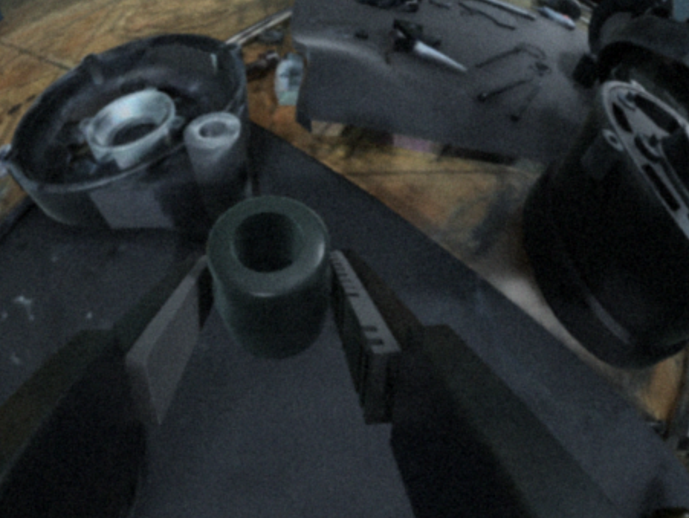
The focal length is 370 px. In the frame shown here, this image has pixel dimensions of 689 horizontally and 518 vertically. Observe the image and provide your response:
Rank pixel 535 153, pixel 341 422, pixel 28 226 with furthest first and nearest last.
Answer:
pixel 535 153, pixel 28 226, pixel 341 422

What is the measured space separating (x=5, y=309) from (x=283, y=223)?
15.7 cm

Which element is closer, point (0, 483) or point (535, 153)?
point (0, 483)

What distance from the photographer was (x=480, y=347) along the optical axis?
0.14 m

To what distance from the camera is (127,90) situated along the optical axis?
7.69 inches

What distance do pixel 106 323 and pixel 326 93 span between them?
0.557 ft

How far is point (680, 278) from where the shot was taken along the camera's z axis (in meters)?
0.10

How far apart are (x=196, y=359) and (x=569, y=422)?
15.9 centimetres

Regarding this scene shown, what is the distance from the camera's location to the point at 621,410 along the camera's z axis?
13.4 cm

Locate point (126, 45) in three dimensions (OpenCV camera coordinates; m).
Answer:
(-0.138, -0.146, 0.186)

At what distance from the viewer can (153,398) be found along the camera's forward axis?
0.139ft

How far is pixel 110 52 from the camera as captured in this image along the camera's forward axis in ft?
0.60

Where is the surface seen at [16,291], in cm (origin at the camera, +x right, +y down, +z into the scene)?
(-15.8, 1.3, 12.8)

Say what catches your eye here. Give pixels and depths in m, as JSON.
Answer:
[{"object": "dark green hollow cylinder", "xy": [286, 312], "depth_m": 0.074}, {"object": "black alternator housing", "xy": [630, 269], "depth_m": 0.114}]

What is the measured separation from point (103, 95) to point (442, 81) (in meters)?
0.25

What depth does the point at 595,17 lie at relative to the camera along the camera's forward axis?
1.098ft

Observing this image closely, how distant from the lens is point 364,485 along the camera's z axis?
112mm

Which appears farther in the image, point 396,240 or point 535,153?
point 535,153
